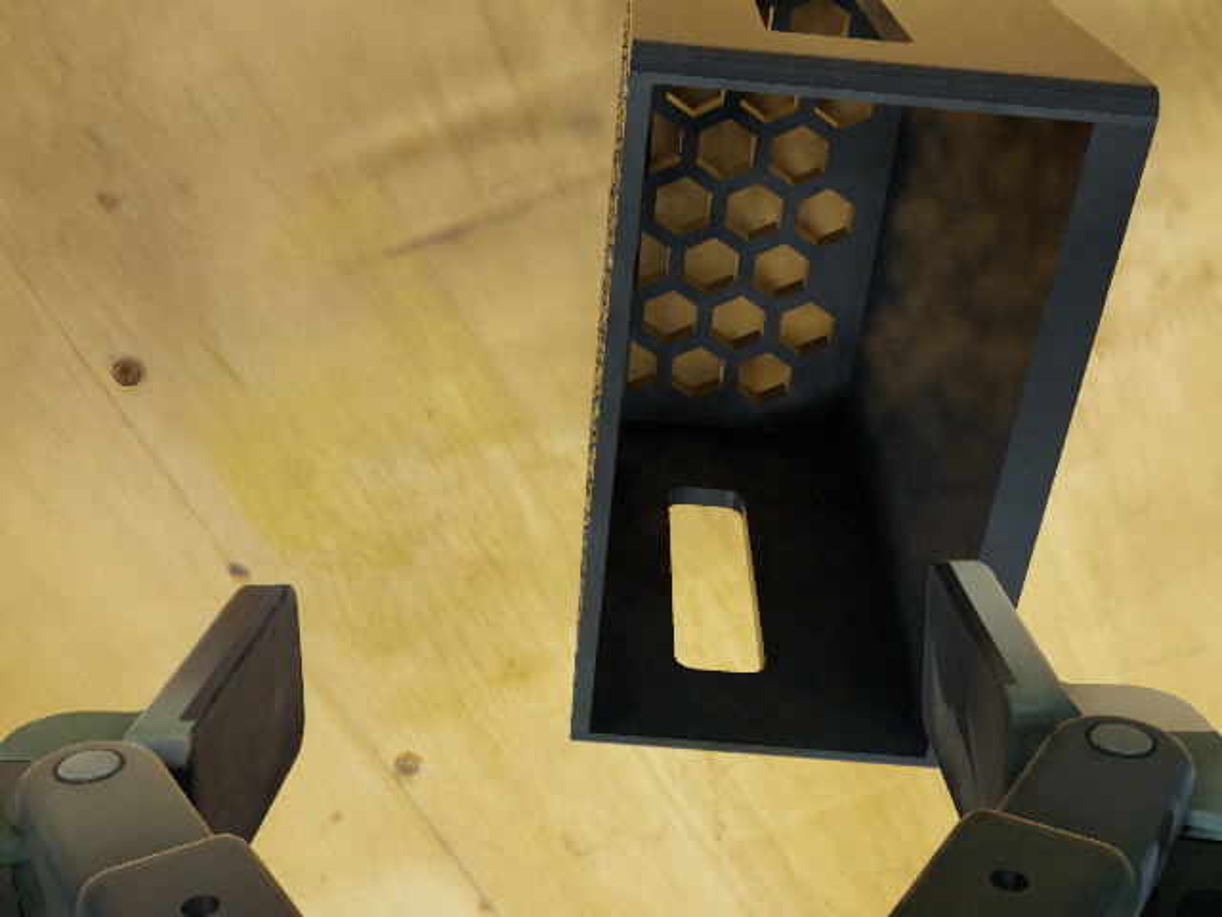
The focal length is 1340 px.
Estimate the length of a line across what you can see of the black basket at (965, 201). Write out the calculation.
Real span ~ 7.9 cm
Edge pixels: (596, 352), (1078, 394)
Span in the image = sqrt((1078 - 596)**2 + (394 - 352)**2) = 484 px
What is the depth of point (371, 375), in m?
0.37
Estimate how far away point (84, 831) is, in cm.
10.3
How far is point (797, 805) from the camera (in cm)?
44.8
